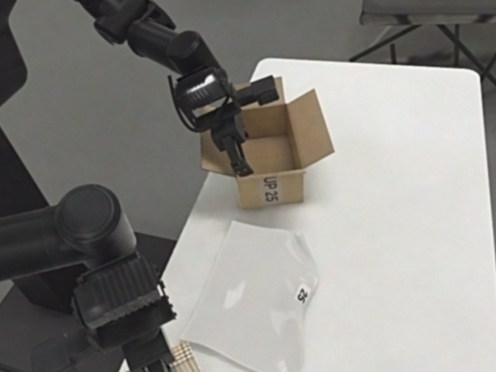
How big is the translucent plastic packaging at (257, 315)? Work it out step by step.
Real span ≈ 27.1 cm
Endpoints: (237, 363), (293, 232)
Span in the image = √((293 − 237)² + (363 − 232)²) = 142 px
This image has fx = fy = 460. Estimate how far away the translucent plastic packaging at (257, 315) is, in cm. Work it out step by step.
Depth = focal length × real span / span in the image = 460 × 27.1 / 142 = 87.8 cm
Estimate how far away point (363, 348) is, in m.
0.754
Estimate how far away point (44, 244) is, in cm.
52.0
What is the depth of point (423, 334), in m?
0.756
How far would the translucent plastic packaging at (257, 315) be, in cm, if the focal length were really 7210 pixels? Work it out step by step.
Depth = focal length × real span / span in the image = 7210 × 27.1 / 142 = 1376.0 cm
